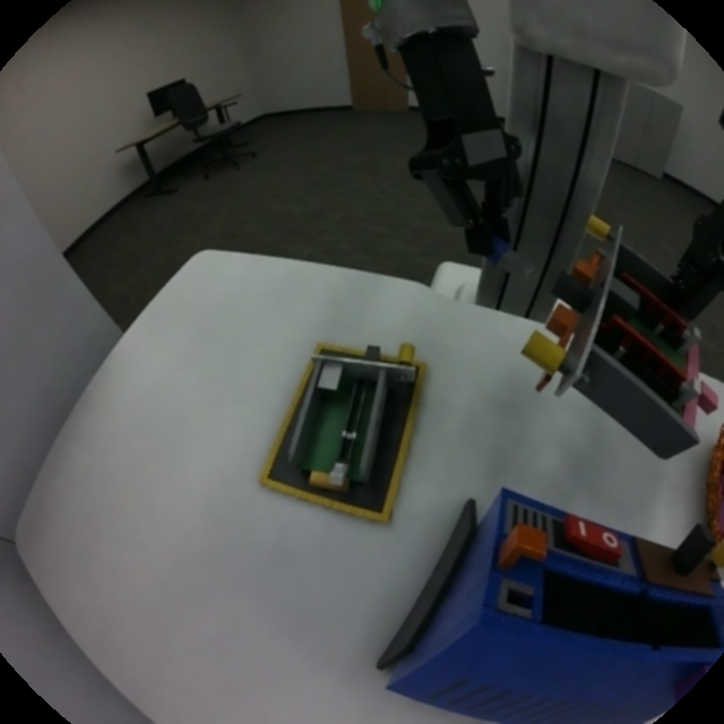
| dist pixel (286, 515) to the brown panel seen at (654, 562) | 0.27 m |
| dist the transceiver seen at (520, 269) to pixel (437, 531) | 0.20 m |
| dist pixel (517, 462) to the card seen at (661, 431) | 0.14 m |
| dist pixel (640, 501) to pixel (444, 120) | 0.36 m |
